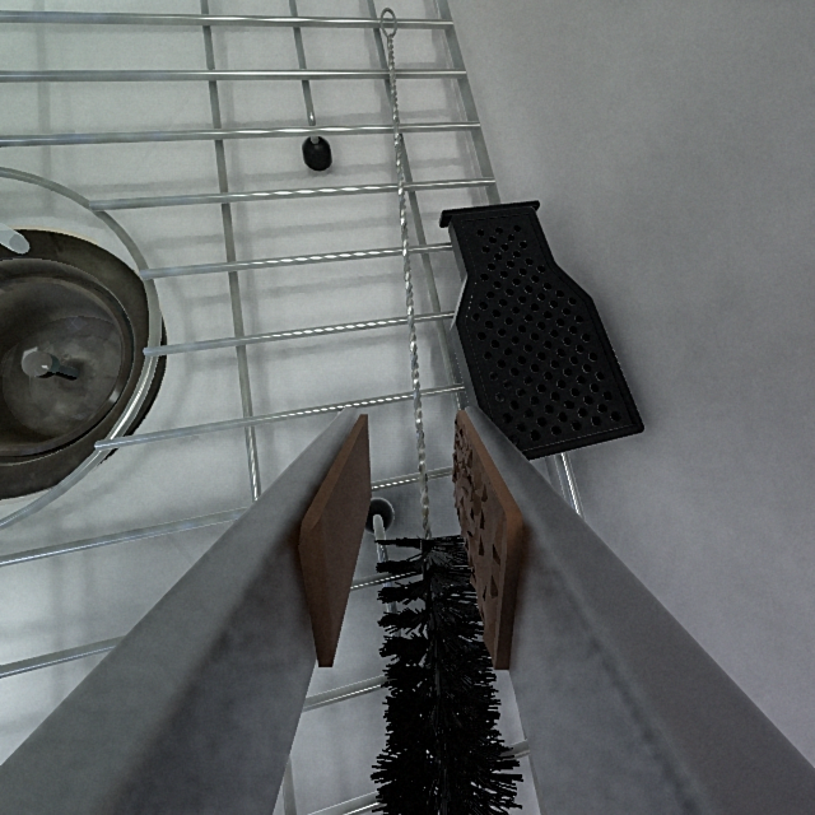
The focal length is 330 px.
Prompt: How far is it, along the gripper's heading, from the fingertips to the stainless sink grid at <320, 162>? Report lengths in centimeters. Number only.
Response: 8.3

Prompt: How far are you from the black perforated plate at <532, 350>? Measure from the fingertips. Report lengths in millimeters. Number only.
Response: 55

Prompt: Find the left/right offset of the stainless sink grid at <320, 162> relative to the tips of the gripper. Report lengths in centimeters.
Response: 4.0 left

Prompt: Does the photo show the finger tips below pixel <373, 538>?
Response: no

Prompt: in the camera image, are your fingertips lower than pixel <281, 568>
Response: no

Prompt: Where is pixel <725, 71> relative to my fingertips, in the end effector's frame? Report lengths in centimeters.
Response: 6.9 right; 8.8 up; 0.9 forward

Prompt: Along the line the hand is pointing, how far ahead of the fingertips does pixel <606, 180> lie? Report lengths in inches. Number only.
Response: 1.7

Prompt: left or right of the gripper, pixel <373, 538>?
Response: left

